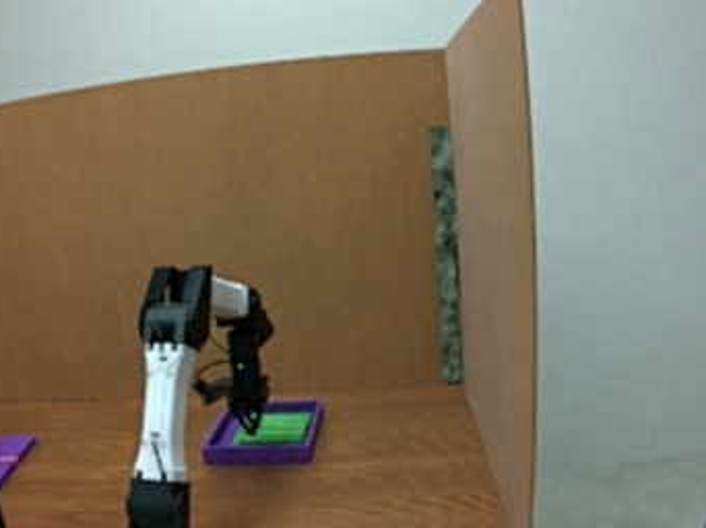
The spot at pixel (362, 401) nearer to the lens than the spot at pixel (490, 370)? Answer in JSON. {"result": false}
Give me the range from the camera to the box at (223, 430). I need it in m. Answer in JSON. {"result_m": 1.42}
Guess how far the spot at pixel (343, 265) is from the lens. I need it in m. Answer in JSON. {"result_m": 1.58}
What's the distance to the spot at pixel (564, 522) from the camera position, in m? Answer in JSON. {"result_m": 2.18}
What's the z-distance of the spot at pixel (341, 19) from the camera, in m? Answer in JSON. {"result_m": 2.26}
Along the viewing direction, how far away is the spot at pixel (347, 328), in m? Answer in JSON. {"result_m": 1.61}
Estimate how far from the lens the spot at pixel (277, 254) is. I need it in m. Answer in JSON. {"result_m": 1.58}
